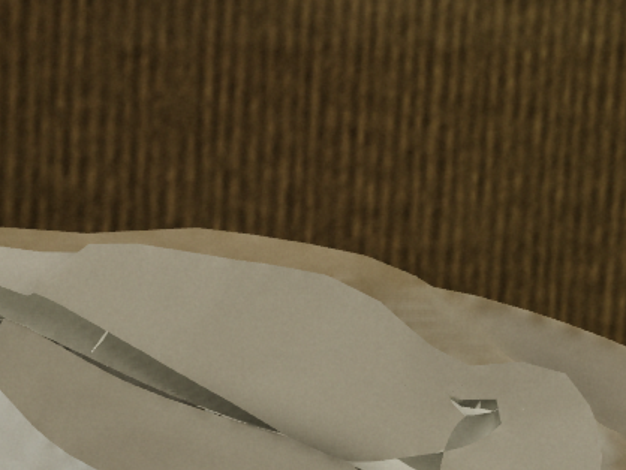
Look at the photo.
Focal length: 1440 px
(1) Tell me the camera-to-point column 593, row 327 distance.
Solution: 28.4 cm.
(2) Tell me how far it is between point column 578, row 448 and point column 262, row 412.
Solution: Roughly 2.9 cm in a straight line.
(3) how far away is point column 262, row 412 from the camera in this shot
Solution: Roughly 13.5 cm.
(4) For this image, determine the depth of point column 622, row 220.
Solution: 28.4 cm.
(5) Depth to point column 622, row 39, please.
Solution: That's 28.2 cm.
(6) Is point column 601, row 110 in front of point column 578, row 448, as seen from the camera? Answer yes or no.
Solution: no
